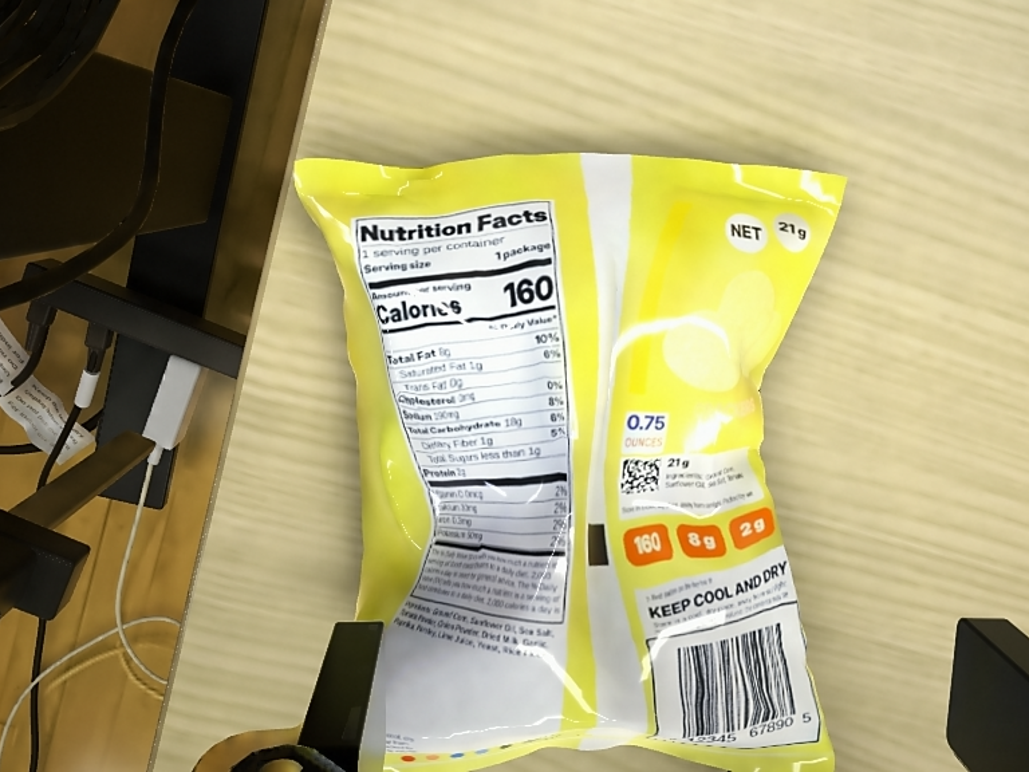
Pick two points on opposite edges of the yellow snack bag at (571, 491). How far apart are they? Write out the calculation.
True size ~ 13.7 cm
Opposite edges: (571, 152), (571, 747)
Size in the image = 747 - 152 = 595 px
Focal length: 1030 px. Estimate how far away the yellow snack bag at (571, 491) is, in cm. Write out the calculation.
Depth = focal length * true size / size in the image = 1030 * 13.7 / 595 = 23.7 cm
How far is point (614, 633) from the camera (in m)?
0.231
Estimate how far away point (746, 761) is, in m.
0.251
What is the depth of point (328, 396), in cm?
27.0
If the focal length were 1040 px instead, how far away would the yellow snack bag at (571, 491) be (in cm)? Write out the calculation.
Depth = focal length * true size / size in the image = 1040 * 13.7 / 595 = 23.9 cm
